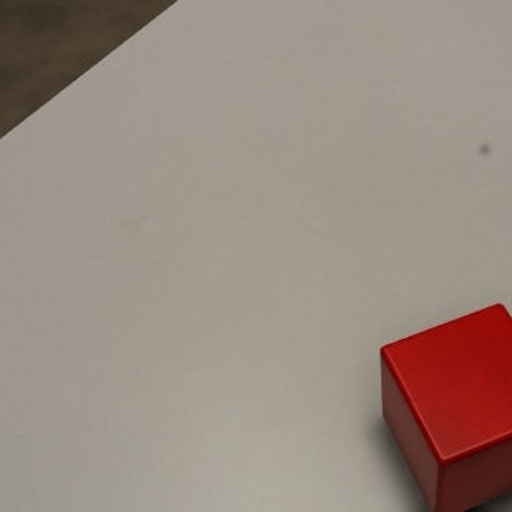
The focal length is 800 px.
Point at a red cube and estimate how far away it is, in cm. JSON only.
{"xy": [457, 380], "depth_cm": 22.0}
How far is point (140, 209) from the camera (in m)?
0.33
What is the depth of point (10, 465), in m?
0.26
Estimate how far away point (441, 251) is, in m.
0.30
